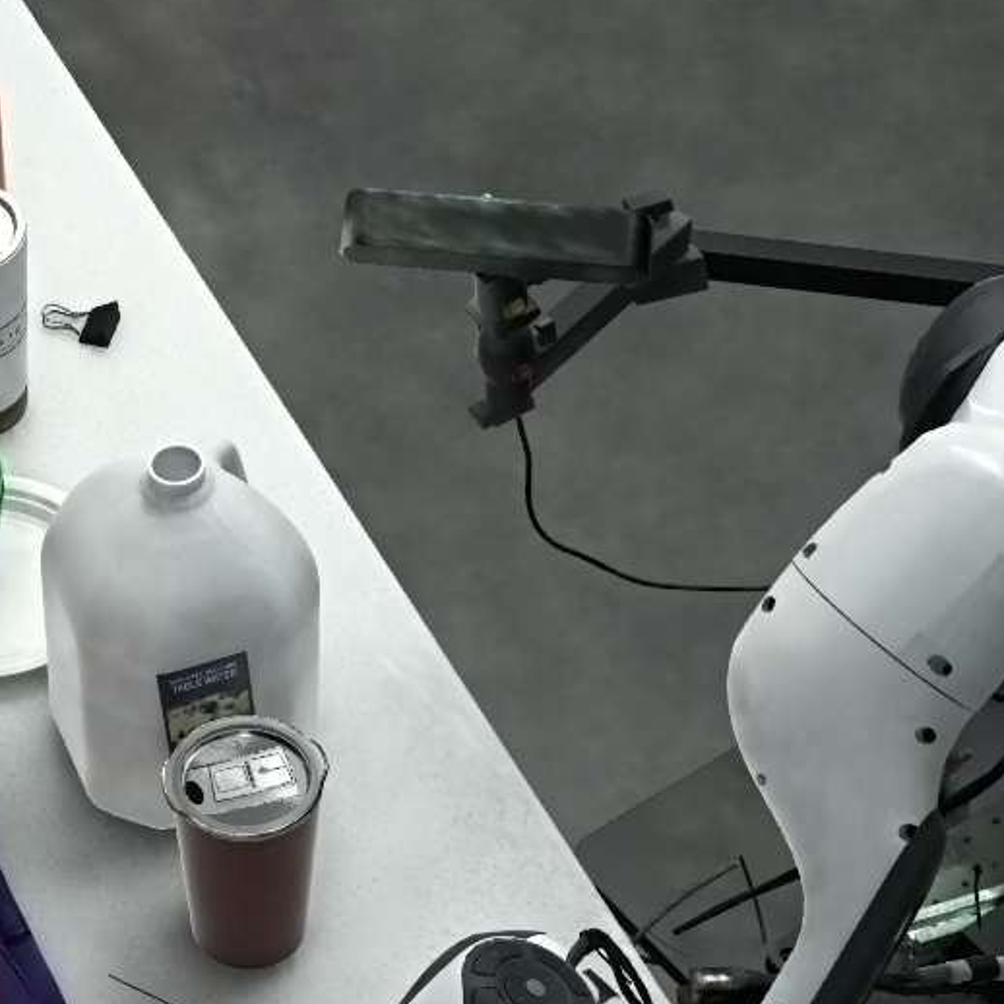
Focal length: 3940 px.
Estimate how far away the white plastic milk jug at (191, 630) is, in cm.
240.1
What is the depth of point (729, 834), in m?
2.541
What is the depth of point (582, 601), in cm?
367.0
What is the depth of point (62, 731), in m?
2.419
